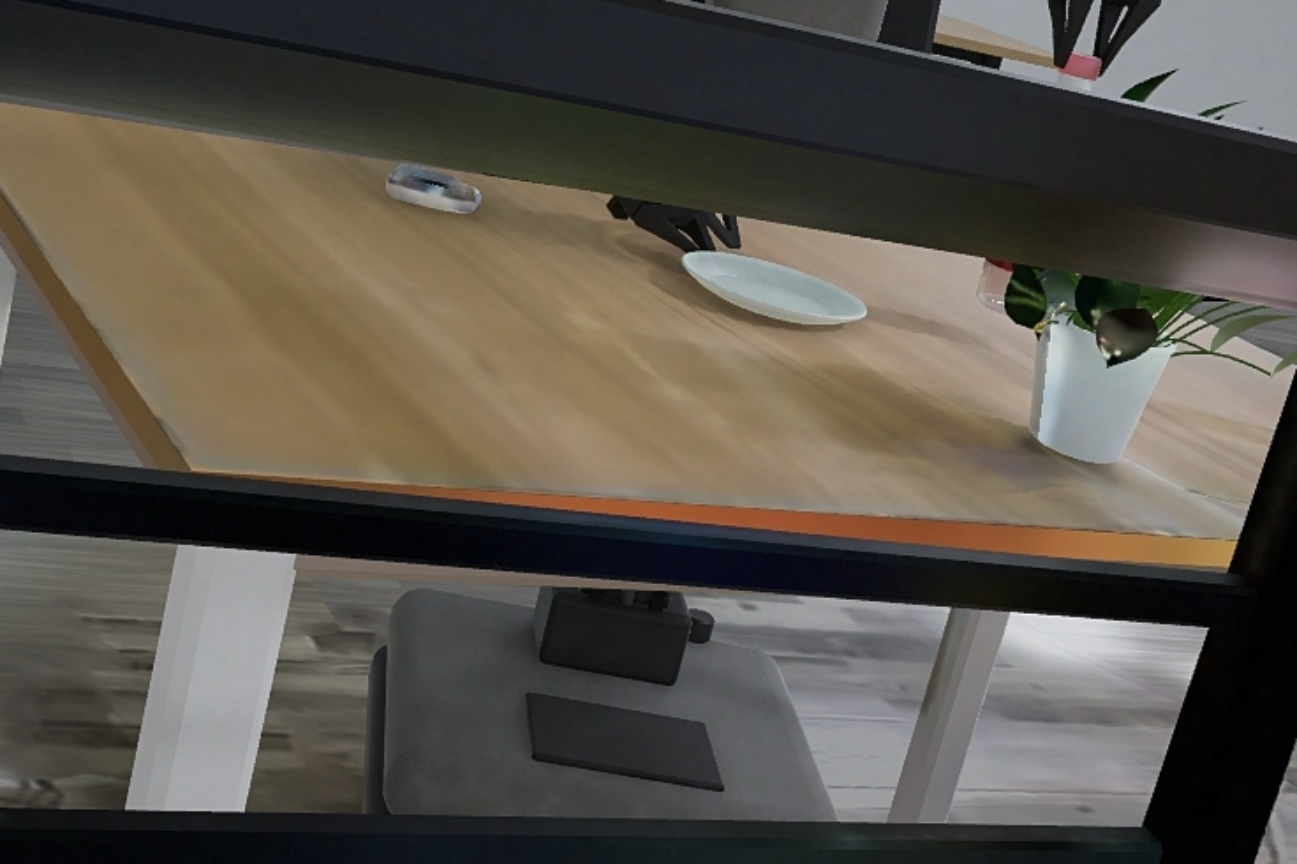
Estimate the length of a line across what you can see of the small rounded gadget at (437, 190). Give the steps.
Real size ≈ 7.7 cm
Opposite edges: (387, 178), (481, 201)
Size in the image = sqrt((481 - 387)^2 + (201 - 178)^2) = 97 px
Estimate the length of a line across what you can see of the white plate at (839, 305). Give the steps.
Real size ≈ 14.7 cm
Opposite edges: (682, 264), (863, 316)
Size in the image = sqrt((863 - 682)^2 + (316 - 264)^2) = 188 px
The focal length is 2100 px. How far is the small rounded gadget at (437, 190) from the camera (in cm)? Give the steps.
Distance from the camera = focal length * real size / size in the image = 2100 * 7.7 / 97 = 166.7 cm
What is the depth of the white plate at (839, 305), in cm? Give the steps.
Distance from the camera = focal length * real size / size in the image = 2100 * 14.7 / 188 = 164.2 cm
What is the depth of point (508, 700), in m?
2.21
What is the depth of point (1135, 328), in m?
1.30
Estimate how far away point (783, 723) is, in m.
2.33
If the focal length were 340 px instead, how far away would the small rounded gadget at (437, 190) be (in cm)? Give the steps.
Distance from the camera = focal length * real size / size in the image = 340 * 7.7 / 97 = 27.0 cm
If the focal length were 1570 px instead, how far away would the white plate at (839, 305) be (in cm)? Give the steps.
Distance from the camera = focal length * real size / size in the image = 1570 * 14.7 / 188 = 122.8 cm
